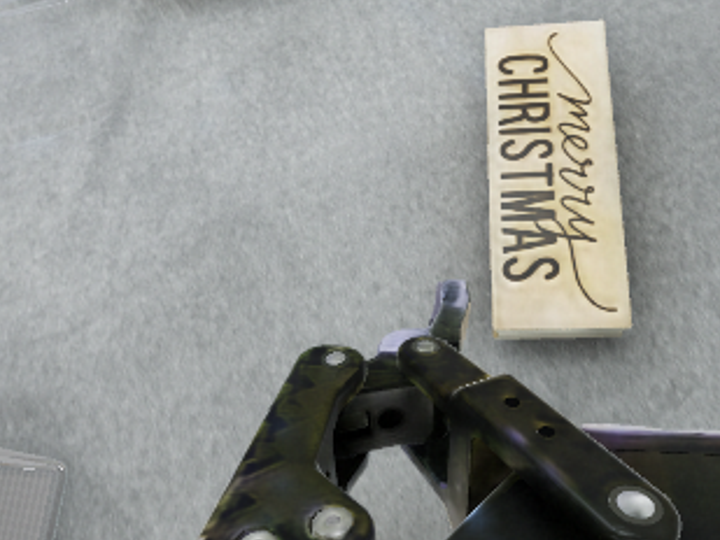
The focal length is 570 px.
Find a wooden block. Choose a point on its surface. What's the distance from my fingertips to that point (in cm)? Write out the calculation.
Where the fingertips would meet: at (592, 302), depth: about 17.3 cm
Wooden block: at (565, 140), depth: about 23.1 cm
Forward = object depth - fingertip depth = 23.1 - 17.3 = 5.8 cm
Right of the fingertips: about 0.5 cm
Down from the fingertips: about -6.5 cm
Straight-line distance = sqrt(forward^2 + right^2 + down^2) = sqrt(5.8^2 + 0.5^2 + (-6.5)^2) = 8.7 cm
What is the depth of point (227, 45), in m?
0.29
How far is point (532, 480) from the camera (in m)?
0.08
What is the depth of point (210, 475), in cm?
23.5
